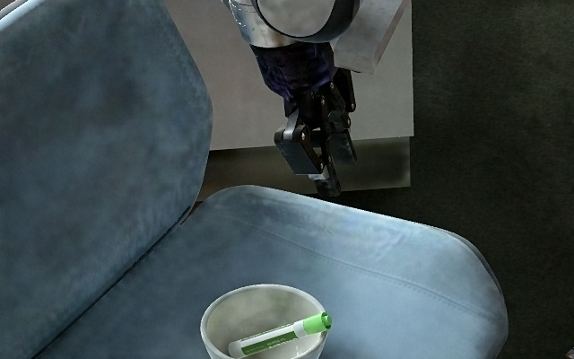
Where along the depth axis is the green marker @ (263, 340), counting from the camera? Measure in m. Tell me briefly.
I'd estimate 2.31 m.
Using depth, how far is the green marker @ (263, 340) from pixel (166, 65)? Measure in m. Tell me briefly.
Best guess: 0.35 m.
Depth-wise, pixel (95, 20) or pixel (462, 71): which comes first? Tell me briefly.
Closer: pixel (95, 20)
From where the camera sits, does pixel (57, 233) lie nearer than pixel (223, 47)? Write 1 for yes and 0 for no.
1
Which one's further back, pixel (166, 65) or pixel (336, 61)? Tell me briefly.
Pixel (166, 65).
